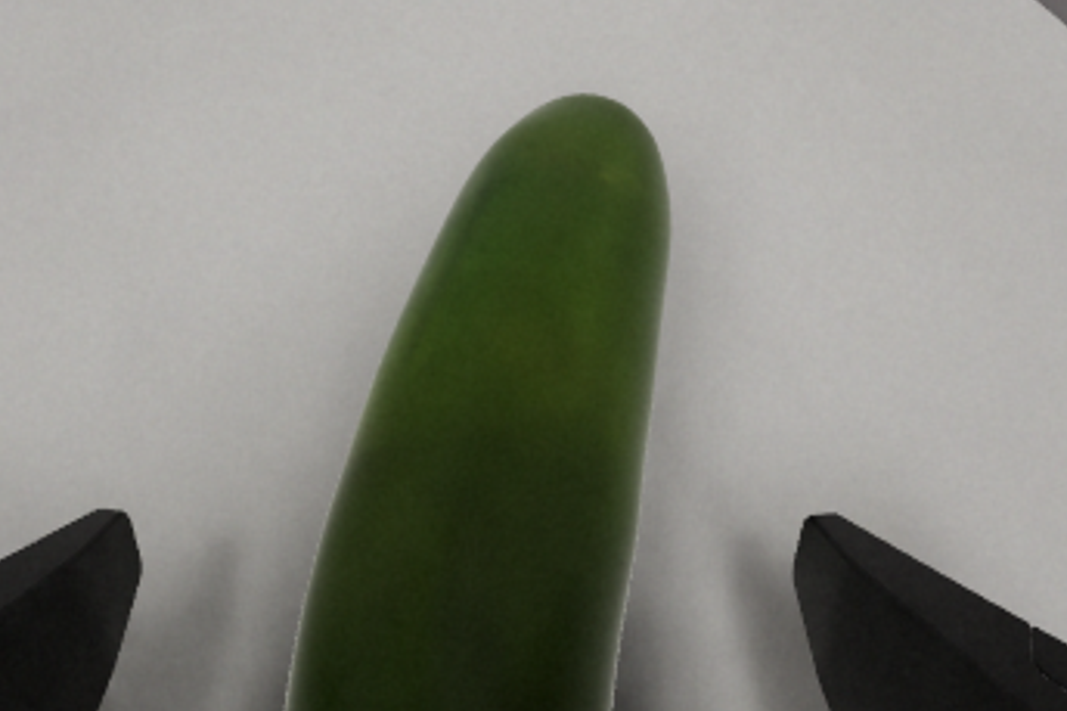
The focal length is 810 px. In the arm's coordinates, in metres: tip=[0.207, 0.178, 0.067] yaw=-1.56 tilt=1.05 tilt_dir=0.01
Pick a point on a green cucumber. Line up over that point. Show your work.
Green cucumber: at (510, 482)
Going straight down, the gripper lands at: (470, 641)
Offset right in the image ≈ 0.005 m
Offset up in the image ≈ 0.009 m
Image right, in the arm's axes = (cos(yaw), sin(yaw)) = (cos(-1.56), sin(-1.56)) = (0.011, -1.000)
Image up, in the arm's axes = (-sin(yaw), cos(yaw)) = (1.000, 0.011)
Move = offset right × image right + offset up × image up = 0.005 × (0.011, -1.000) + 0.009 × (1.000, 0.011) = (0.009, -0.005) m
New position = tip + move = (0.207, 0.178) + (0.009, -0.005) = (0.216, 0.173) m
Length of the move = √(0.009² + (-0.005)²) = 0.010 m
Already lined up (within 0.02 m)? 0.010 < 0.02, so yes
